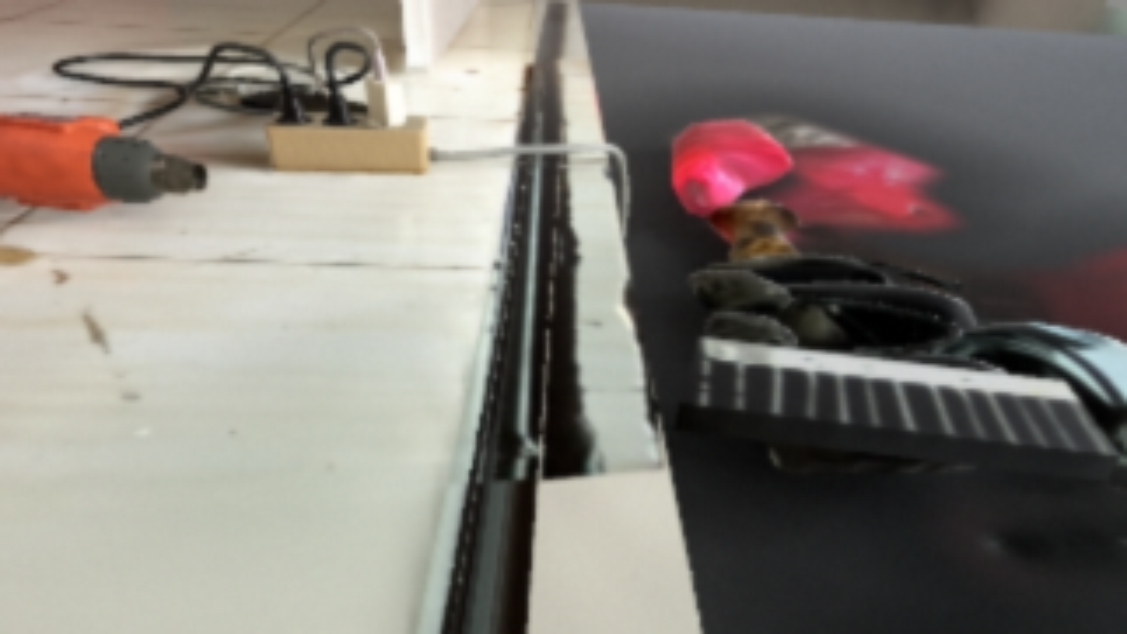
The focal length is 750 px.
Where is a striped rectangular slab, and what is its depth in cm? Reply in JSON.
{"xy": [778, 380], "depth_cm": 52.4}
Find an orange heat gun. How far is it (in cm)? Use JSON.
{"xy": [40, 152], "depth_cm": 60.9}
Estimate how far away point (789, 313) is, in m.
0.81
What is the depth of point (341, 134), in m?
0.74
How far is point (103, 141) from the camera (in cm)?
61.8
